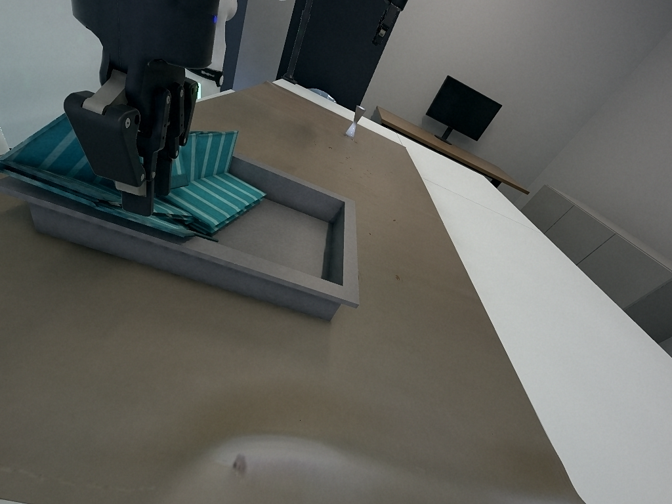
Pixel 100,39 sits 15.4 centimetres from the camera.
The distance separating pixel 283,381 and pixel 92,234 is roughly 25.9 centimetres.
In camera coordinates, pixel 609,444 has a depth of 41.2 centimetres.
As for pixel 165,365 and pixel 92,234, the farther away is pixel 92,234.
The distance from pixel 272,292 to pixel 100,39 is 25.7 centimetres.
Looking through the camera, pixel 478,448 is about 31.5 centimetres away.
